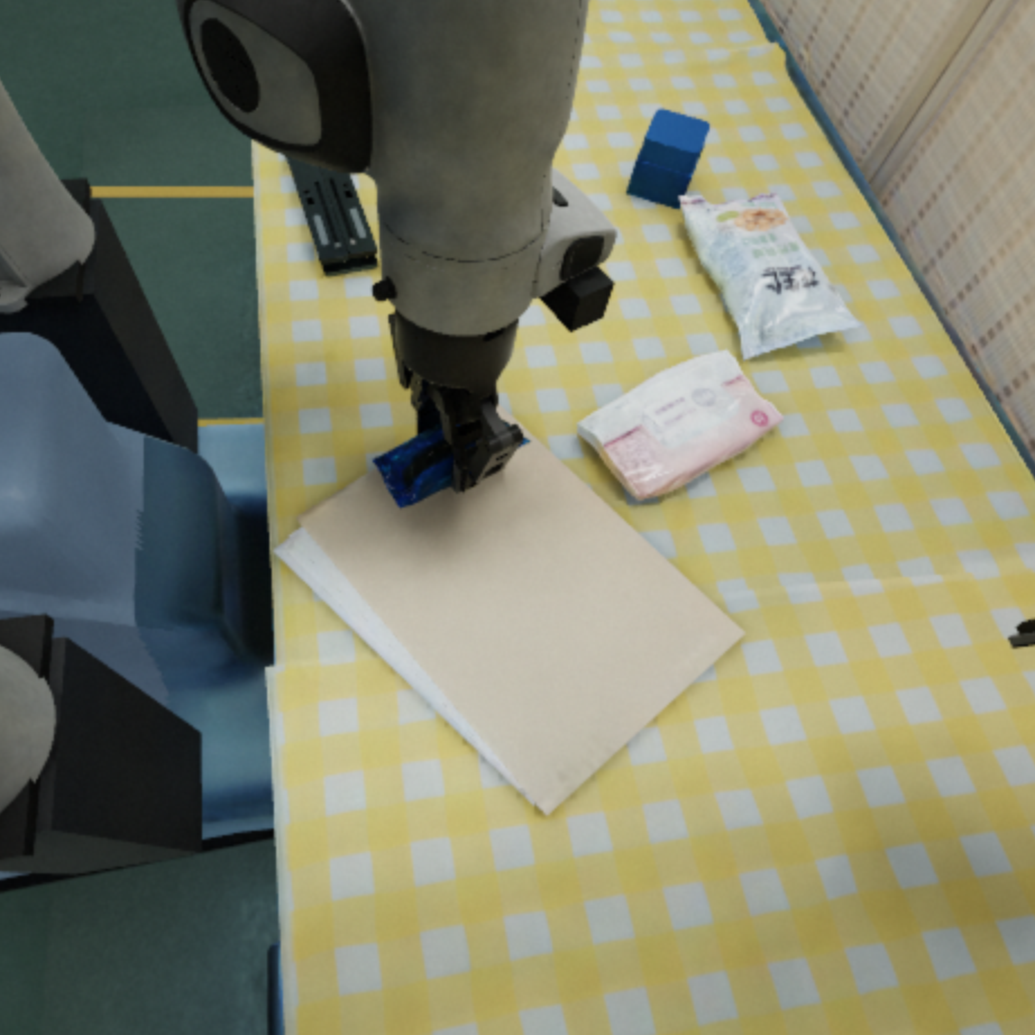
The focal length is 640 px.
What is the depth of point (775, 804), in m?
0.46
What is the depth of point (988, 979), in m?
0.42
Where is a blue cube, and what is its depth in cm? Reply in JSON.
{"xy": [674, 151], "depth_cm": 66.5}
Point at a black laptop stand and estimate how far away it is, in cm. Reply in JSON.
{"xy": [337, 252], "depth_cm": 63.2}
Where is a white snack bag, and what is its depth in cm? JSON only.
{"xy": [757, 295], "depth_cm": 62.1}
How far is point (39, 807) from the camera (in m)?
0.44
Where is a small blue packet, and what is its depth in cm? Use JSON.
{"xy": [418, 481], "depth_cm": 49.4}
